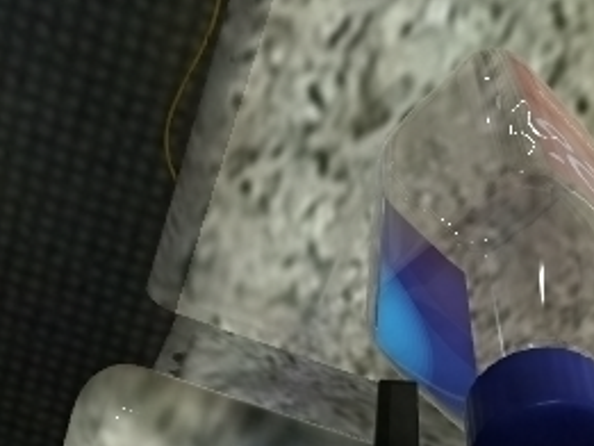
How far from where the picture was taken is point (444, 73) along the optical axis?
309 millimetres

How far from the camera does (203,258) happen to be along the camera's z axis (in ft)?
1.138

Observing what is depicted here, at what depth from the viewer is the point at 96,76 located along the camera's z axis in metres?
1.270

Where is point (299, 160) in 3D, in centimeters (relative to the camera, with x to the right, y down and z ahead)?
(0.1, -2.1, 32.7)

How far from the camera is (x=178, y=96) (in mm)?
1262

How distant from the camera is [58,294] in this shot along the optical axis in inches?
55.75

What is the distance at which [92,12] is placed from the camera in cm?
123.7

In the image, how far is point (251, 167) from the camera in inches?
13.00

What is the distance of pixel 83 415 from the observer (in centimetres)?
25.2

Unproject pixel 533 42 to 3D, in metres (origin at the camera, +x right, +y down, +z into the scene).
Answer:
(0.078, -0.059, 0.301)

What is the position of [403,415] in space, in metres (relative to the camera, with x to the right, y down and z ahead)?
(0.018, 0.032, 0.147)

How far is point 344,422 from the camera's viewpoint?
33.0cm
